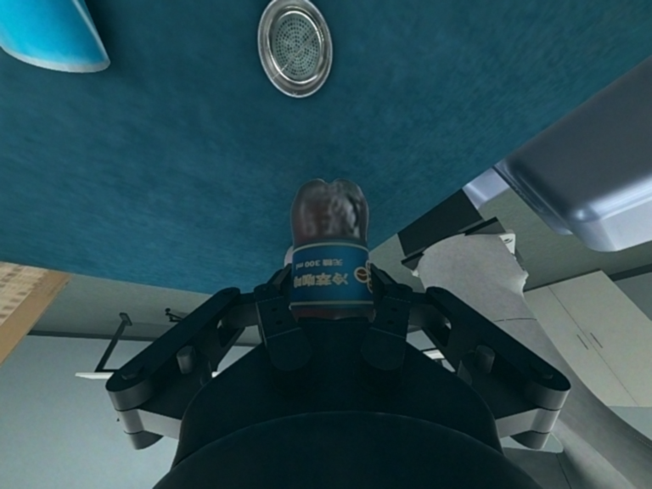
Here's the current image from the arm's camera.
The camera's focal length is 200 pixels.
Q1. Which sits in front relative to the camera, pixel <194, 379> or the silver strainer at <282, 33>?
A1. pixel <194, 379>

Q2. Any idea how far the silver strainer at <282, 33> is from pixel <431, 366> (centimetres)?
A2. 21.4

Q3. At what distance from the camera does pixel <148, 225> appear (centimetres)?
A3. 29.3

Q4. Based on this photo, what's the distance between pixel <442, 343> and pixel <194, 379> (centimetres)?
A4. 10.5

Q5. Find the depth of pixel <434, 12>. (in centimetres)
A5. 13.4

